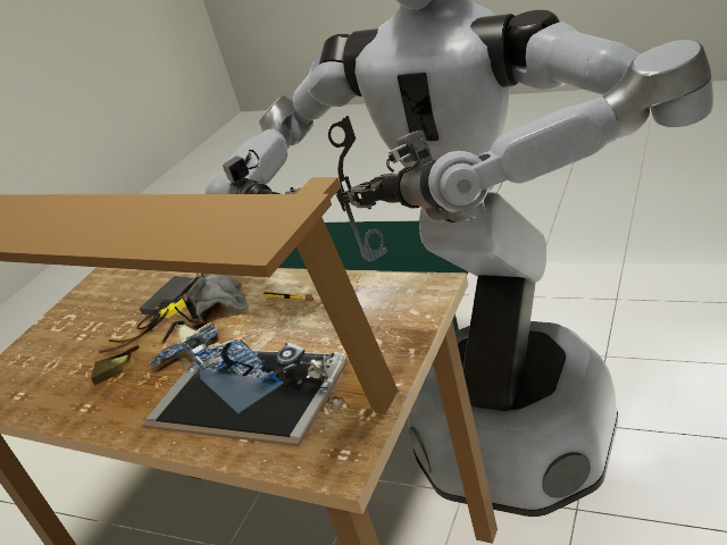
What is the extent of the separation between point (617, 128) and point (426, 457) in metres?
1.152

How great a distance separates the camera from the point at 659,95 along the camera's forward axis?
1.102m

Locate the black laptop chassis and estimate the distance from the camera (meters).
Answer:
(306, 376), 1.426 meters

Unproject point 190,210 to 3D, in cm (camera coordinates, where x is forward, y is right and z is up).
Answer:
(113.3, -26.0, 9.3)

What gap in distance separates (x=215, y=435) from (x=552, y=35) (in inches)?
36.67

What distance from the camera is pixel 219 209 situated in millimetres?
1112

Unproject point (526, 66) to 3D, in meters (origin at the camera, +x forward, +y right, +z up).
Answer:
(1.402, 0.303, 0.383)

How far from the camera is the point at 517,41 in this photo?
4.531 ft

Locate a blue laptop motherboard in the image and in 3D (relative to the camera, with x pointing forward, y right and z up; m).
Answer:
[240, 362], at (1.503, -0.245, -0.180)

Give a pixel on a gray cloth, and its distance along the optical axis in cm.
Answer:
(217, 292), 170.6 cm

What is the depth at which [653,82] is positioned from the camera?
109.5 cm

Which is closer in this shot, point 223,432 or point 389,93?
point 223,432

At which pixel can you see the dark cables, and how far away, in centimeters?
(148, 328), 170.7 centimeters

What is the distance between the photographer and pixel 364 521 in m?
1.271

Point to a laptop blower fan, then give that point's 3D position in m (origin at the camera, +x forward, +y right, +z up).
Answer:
(287, 359), at (1.472, -0.147, -0.169)

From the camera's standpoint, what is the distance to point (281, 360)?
147.5cm

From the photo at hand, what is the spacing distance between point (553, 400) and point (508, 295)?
287 millimetres

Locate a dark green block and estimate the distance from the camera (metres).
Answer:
[100,368], 1.598 metres

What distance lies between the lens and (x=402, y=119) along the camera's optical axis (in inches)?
59.14

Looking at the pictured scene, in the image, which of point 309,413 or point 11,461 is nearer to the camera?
point 309,413

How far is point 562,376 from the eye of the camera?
196.4 centimetres

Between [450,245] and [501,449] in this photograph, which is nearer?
[450,245]

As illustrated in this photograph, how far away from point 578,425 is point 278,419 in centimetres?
87.0
